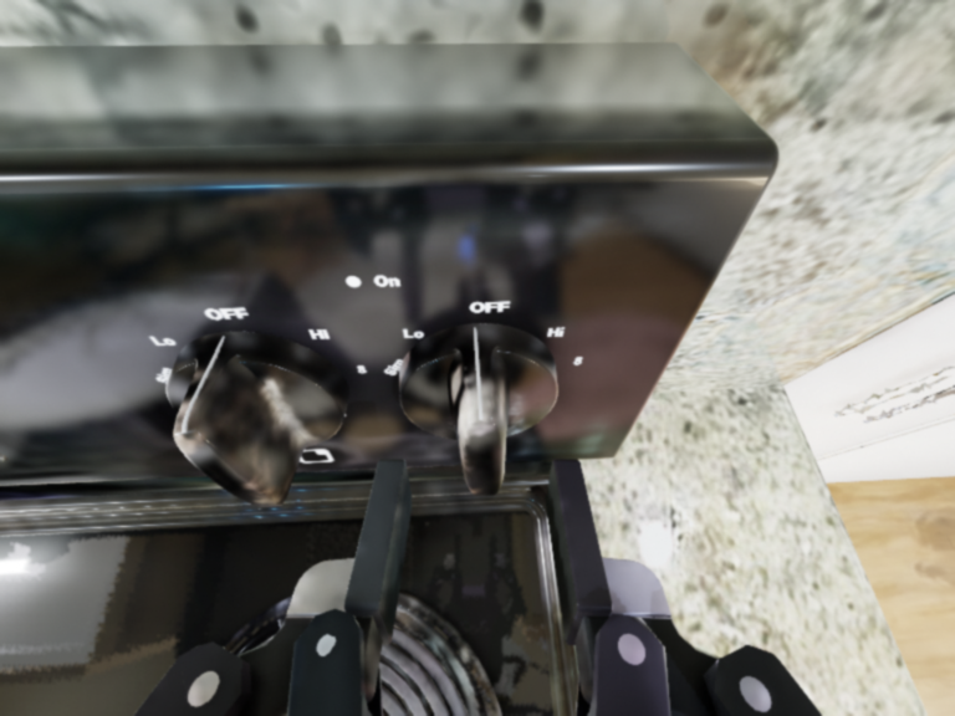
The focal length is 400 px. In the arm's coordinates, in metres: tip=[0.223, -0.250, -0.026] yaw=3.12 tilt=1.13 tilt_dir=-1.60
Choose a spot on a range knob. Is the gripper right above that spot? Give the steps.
Range knob: pixel (506, 367)
Spot straight below the gripper: (478, 480)
Offset right in the image ~ 0.008 m
Offset up in the image ~ 0.028 m
Image right, in the arm's axes = (cos(yaw), sin(yaw)) = (cos(3.12), sin(3.12)) = (-1.000, 0.022)
Image up, in the arm's axes = (-sin(yaw), cos(yaw)) = (-0.022, -1.000)
Move = offset right * image right + offset up * image up = 0.008 * (-1.000, 0.022) + 0.028 * (-0.022, -1.000) = (-0.009, -0.028) m
New position = tip + move = (0.223, -0.250) + (-0.009, -0.028) = (0.214, -0.278) m
Distance to move = sqrt((-0.009)**2 + (-0.028)**2) = 0.029 m
Lined up (within 0.02 m)? 0.029 >= 0.02, so no
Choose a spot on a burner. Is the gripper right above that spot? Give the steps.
Burner: pixel (414, 647)
Spot straight below the gripper: (478, 480)
Offset right in the image ~ -0.038 m
Offset up in the image ~ -0.073 m
Image right, in the arm's axes = (cos(yaw), sin(yaw)) = (cos(3.12), sin(3.12)) = (-1.000, 0.022)
Image up, in the arm's axes = (-sin(yaw), cos(yaw)) = (-0.022, -1.000)
Move = offset right * image right + offset up * image up = -0.038 * (-1.000, 0.022) + (-0.073) * (-0.022, -1.000) = (0.040, 0.072) m
New position = tip + move = (0.223, -0.250) + (0.040, 0.072) = (0.263, -0.178) m
Distance to move = sqrt(0.040**2 + 0.072**2) = 0.082 m
Lined up (within 0.02 m)? 0.082 >= 0.02, so no
